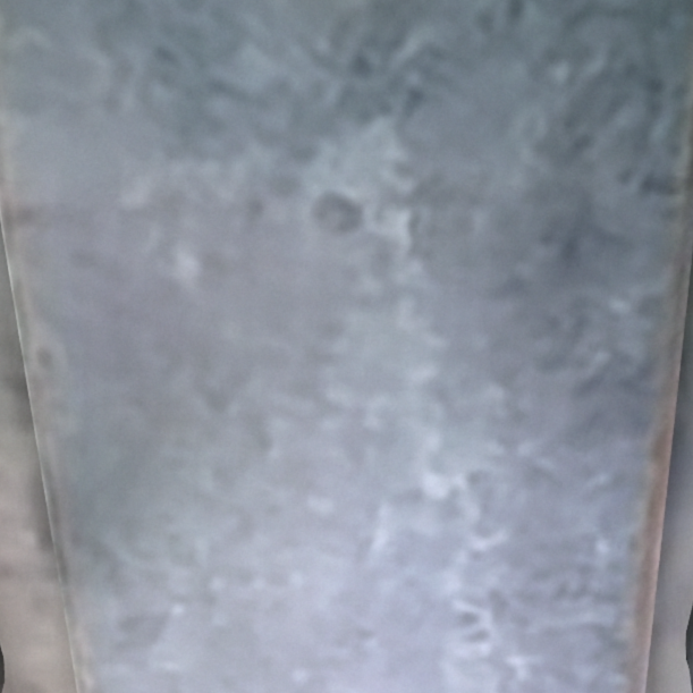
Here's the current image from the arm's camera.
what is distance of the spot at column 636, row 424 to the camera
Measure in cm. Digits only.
10.0
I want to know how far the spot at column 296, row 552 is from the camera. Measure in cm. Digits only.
10.3
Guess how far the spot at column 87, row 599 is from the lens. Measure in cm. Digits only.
10.4
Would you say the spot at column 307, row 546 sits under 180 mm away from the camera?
Yes.
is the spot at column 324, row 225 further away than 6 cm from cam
Yes.
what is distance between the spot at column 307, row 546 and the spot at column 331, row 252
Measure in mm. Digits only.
44
